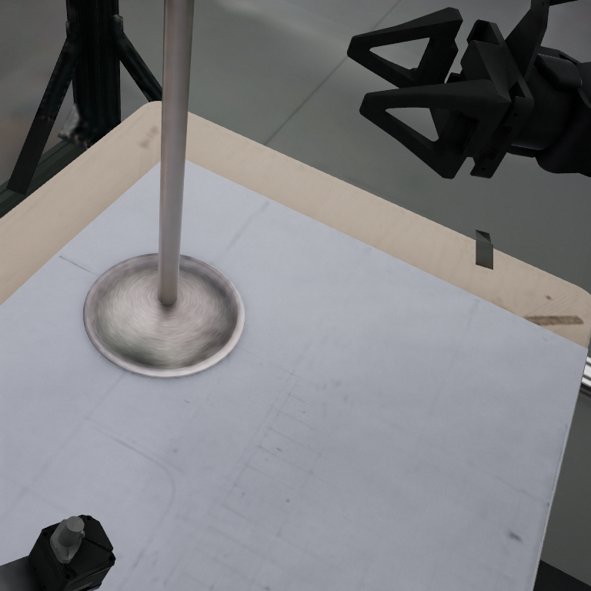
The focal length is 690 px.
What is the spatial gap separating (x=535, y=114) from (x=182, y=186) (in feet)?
0.85

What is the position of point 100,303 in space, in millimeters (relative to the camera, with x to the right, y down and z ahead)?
(-177, 7, 628)

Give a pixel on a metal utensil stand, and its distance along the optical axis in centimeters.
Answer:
(136,309), 61.8 centimeters

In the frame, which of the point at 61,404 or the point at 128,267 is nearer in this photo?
the point at 61,404

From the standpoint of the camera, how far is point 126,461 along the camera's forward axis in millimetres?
545

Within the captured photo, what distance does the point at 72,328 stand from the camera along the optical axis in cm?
61.8

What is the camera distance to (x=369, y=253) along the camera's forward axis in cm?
74.3

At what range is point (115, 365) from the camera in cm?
60.0

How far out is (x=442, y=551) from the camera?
0.54 m

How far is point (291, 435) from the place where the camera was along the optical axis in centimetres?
58.5

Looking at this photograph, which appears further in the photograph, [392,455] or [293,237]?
[293,237]

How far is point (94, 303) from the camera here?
0.63 m

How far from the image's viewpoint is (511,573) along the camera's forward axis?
1.768ft

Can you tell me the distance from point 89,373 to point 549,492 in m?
0.41

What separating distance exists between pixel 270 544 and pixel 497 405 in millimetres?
254

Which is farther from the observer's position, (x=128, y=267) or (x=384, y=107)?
(x=128, y=267)

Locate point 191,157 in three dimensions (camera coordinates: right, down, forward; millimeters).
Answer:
(-124, -165, 826)

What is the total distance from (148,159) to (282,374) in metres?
0.34
